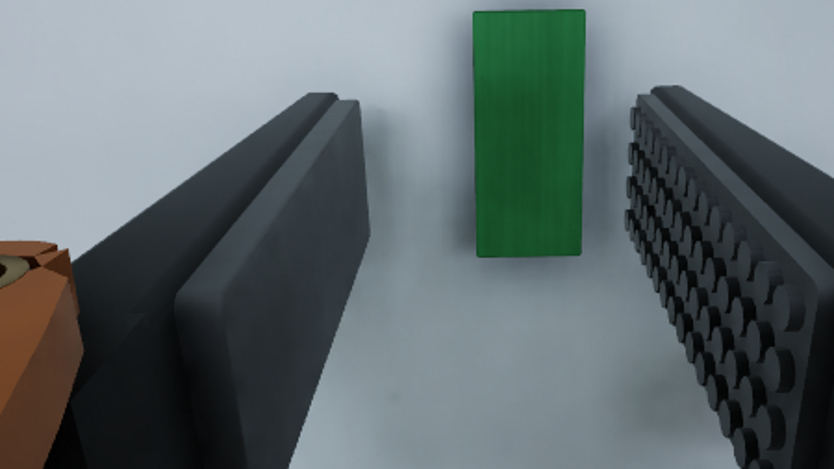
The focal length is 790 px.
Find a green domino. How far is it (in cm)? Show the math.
Position in the image: (521, 132)
Endpoints: (529, 9), (529, 257)
Size in the image = 257 - 9 = 248 px
Real size ≈ 4.2 cm
Distance = focal length * real size / size in the image = 790 * 4.2 / 248 = 13.4 cm
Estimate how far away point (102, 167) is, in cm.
14.4
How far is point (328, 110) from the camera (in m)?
0.100
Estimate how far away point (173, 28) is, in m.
0.138
